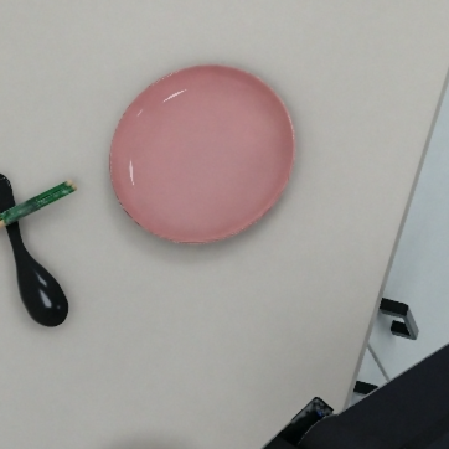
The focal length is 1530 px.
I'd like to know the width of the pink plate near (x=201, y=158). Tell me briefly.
17 centimeters, roughly.

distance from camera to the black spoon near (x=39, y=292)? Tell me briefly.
It's roughly 137 centimeters from the lens.

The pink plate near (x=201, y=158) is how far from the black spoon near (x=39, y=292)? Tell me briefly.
My estimate is 19 centimeters.

